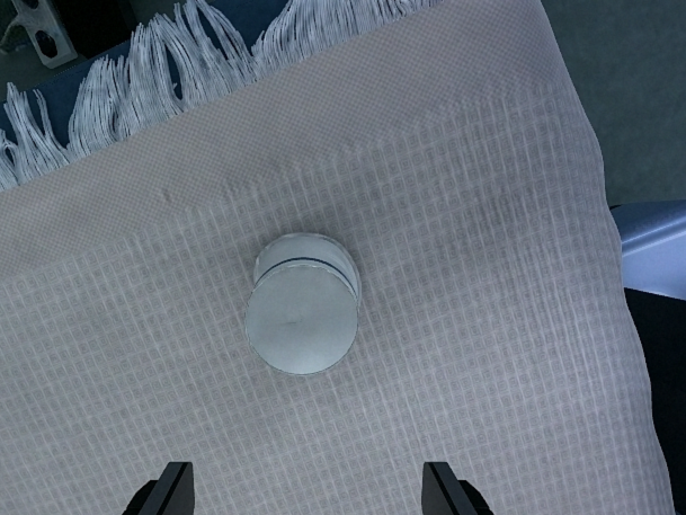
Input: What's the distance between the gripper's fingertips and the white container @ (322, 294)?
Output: 68 millimeters
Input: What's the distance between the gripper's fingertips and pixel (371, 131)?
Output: 192 millimeters
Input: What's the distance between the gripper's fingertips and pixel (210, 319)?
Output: 140 millimeters
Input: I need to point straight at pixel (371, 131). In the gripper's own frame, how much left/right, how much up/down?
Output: 40 millimeters to the right / 147 millimeters up
